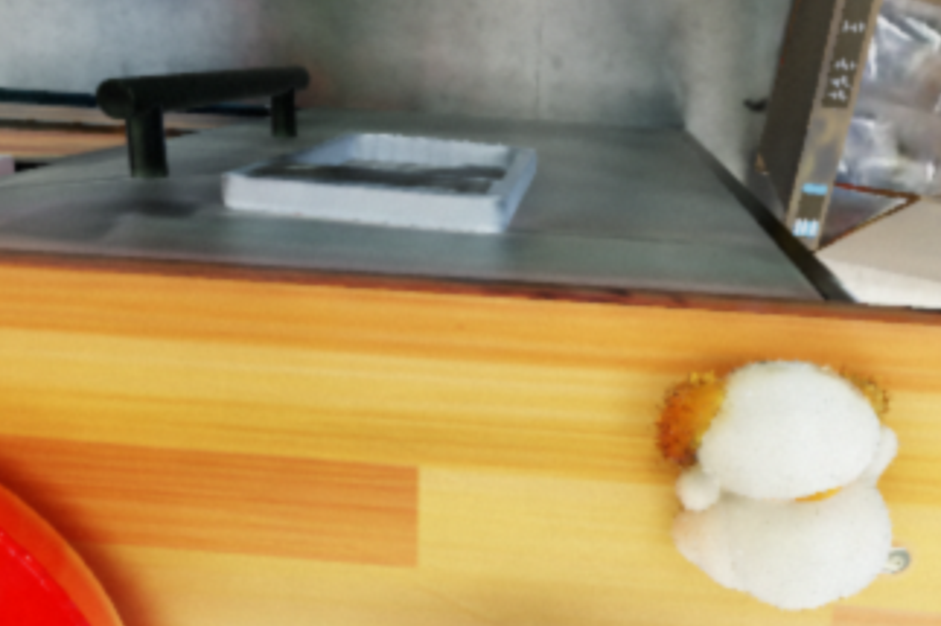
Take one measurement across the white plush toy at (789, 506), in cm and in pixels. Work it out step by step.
Physical size ≈ 5.3 cm
Opposite edges: (762, 361), (808, 608)
Apparent size = √((808 − 762)² + (608 − 361)²) = 251 px
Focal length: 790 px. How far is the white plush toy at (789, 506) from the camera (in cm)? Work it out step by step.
Depth = focal length × physical size ÷ apparent size = 790 × 5.3 ÷ 251 = 16.7 cm
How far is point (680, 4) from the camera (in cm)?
68.6
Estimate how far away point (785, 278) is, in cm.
26.2
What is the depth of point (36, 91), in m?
0.728
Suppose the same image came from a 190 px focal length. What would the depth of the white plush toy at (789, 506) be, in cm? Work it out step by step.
Depth = focal length × physical size ÷ apparent size = 190 × 5.3 ÷ 251 = 4.0 cm
